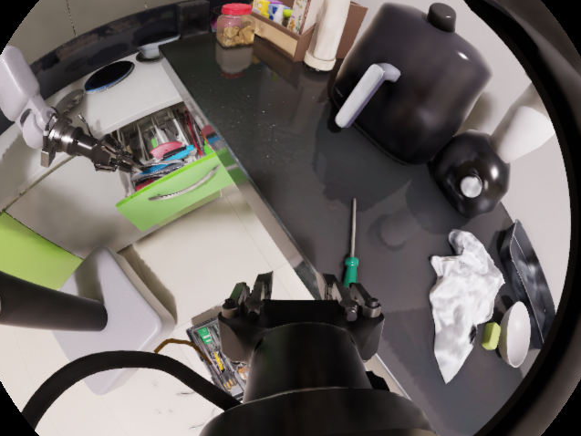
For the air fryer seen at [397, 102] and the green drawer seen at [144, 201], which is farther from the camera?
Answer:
The green drawer is farther.
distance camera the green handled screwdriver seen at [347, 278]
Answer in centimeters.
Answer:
Its depth is about 27.5cm.
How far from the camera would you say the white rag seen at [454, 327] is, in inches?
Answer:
Looks like 10.7in.
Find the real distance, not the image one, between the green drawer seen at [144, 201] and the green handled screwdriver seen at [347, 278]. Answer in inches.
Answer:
Around 19.1in, point to point.
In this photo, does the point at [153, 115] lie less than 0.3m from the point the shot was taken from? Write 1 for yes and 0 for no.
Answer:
0
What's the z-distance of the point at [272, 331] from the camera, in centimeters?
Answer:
The point at [272, 331] sits about 8.8cm away.
